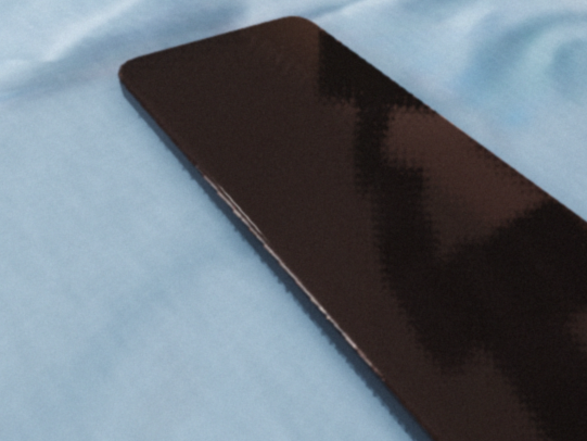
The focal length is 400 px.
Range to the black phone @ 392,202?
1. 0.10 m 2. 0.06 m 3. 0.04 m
1. 0.10 m
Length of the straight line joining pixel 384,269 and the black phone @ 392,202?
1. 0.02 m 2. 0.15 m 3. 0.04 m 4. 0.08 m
1. 0.02 m
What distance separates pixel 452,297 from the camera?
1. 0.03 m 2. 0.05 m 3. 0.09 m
3. 0.09 m
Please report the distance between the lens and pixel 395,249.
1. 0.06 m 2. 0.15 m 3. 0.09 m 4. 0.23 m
3. 0.09 m
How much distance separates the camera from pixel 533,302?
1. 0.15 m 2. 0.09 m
2. 0.09 m
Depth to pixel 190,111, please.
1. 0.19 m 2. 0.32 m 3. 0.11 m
3. 0.11 m
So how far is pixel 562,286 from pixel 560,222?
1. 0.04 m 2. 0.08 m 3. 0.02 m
3. 0.02 m
